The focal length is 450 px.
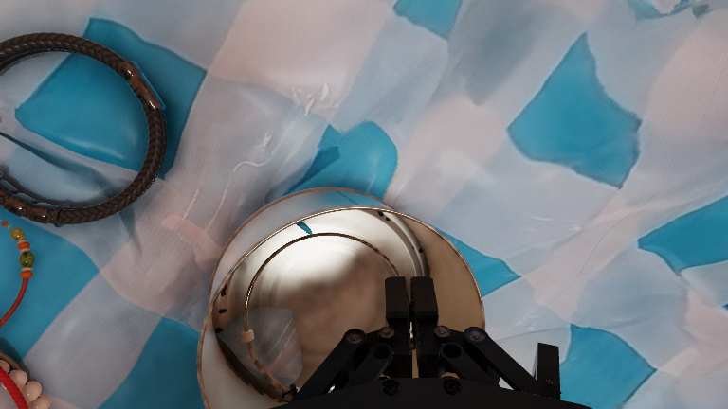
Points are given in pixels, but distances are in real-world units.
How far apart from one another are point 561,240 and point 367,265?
0.102 meters

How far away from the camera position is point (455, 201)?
0.207 metres

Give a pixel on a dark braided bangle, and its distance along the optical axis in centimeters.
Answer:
(119, 65), 17.7 centimeters

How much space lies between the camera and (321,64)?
7.81 inches

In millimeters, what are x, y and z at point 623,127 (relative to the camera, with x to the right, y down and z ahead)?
(127, -38, 220)

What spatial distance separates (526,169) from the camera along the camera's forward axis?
20.6 cm

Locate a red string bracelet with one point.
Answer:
[14, 394]

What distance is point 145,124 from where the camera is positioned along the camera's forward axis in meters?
0.196

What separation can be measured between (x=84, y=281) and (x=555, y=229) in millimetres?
218

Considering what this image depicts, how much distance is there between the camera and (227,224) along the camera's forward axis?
19.5 cm

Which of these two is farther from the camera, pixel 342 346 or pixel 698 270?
pixel 698 270

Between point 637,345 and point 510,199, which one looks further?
point 637,345

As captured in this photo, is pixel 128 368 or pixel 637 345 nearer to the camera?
pixel 128 368

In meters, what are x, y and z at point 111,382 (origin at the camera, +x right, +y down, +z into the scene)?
(-0.111, 0.078, 0.196)

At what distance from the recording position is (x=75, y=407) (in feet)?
0.618

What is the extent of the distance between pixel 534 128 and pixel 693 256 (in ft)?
0.442

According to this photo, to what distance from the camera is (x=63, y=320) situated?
0.602 feet

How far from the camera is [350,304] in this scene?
0.201 meters

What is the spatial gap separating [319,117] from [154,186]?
81mm
